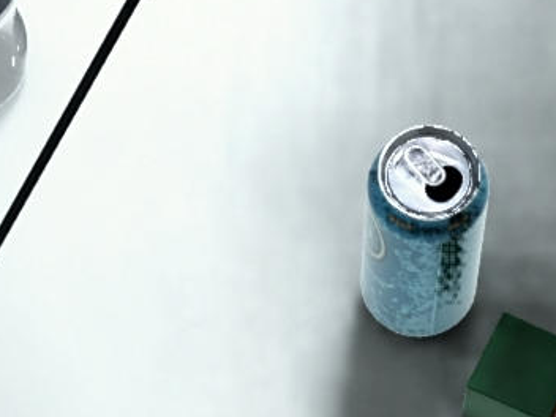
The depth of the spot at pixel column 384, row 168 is 2.06 m.
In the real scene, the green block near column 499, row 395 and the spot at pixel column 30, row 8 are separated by 0.37 m, point to point.
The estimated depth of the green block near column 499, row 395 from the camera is 2.13 m.
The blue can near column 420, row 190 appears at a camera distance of 2.06 m.
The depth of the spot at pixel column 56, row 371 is 2.19 m.
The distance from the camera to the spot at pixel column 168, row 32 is 2.27 m.
